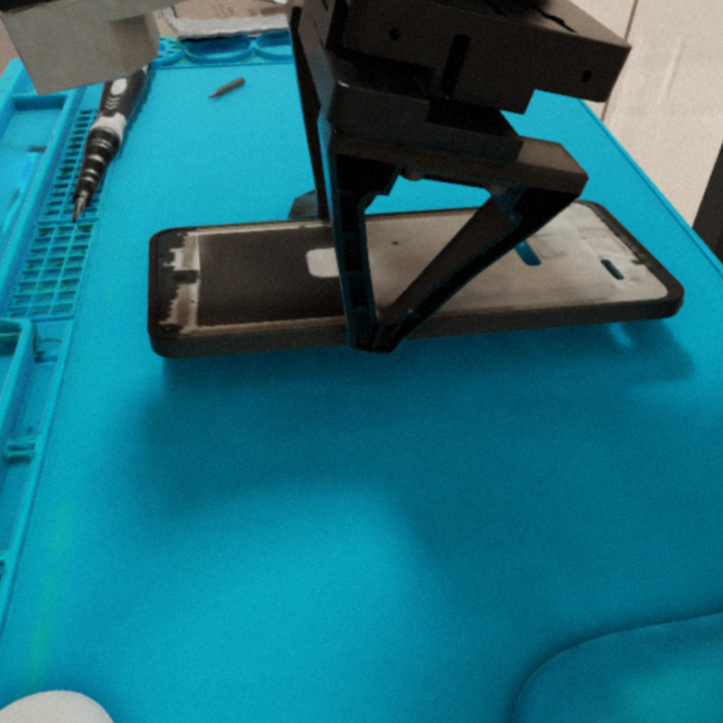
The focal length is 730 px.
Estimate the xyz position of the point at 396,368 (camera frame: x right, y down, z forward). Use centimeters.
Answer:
(1.1, 0.2, 23.8)

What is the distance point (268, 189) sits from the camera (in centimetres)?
31.7

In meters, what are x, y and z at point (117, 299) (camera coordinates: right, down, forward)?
(-0.088, -0.022, 0.263)

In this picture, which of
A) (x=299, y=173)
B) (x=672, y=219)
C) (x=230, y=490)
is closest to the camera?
(x=230, y=490)

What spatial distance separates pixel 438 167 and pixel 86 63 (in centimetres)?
8.8

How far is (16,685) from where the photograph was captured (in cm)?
16.6

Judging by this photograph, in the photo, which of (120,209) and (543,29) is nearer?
(543,29)

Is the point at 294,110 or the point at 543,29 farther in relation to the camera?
the point at 294,110

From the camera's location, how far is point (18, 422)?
0.725 feet

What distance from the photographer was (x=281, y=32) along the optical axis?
0.447m

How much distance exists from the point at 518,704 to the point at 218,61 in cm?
37.2

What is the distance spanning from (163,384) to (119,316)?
40 mm

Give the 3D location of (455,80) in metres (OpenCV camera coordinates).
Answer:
(0.020, -0.061, 0.155)

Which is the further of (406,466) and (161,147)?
(161,147)

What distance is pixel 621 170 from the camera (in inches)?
12.93

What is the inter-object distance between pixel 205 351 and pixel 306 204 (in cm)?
11.5

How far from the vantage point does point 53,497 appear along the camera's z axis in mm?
202

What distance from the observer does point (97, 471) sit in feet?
0.682

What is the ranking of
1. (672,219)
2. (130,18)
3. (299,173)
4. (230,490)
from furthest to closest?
(299,173) > (672,219) > (230,490) > (130,18)

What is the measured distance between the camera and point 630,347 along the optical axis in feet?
0.804

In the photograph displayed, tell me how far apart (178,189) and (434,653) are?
0.226 meters

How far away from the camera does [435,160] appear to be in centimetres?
15.9

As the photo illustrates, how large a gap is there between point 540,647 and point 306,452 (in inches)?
3.17
